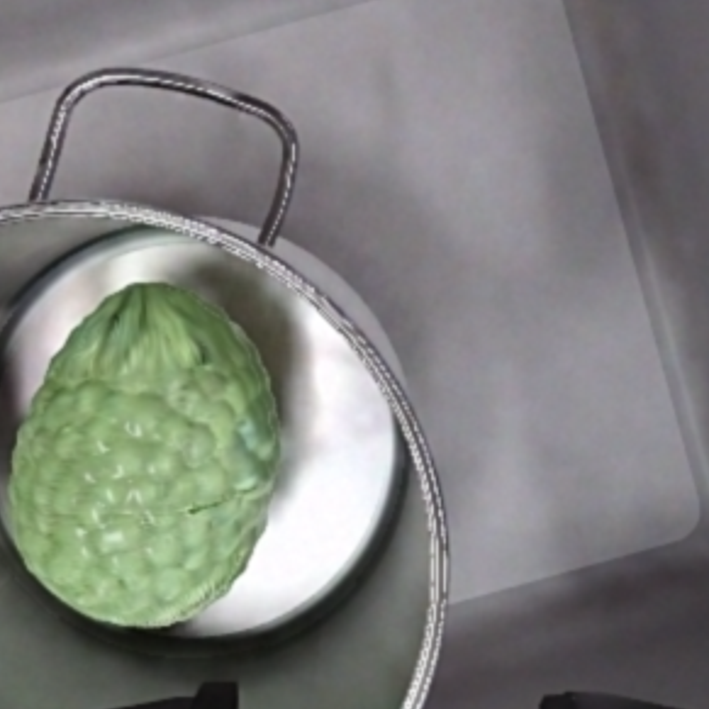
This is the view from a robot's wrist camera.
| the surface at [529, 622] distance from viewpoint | 18.7 centimeters. |
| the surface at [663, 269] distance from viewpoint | 17.6 centimeters. |
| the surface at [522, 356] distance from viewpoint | 18.1 centimeters. |
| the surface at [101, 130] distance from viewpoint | 17.7 centimeters. |
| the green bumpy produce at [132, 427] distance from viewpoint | 13.8 centimeters. |
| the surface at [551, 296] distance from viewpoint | 17.9 centimeters. |
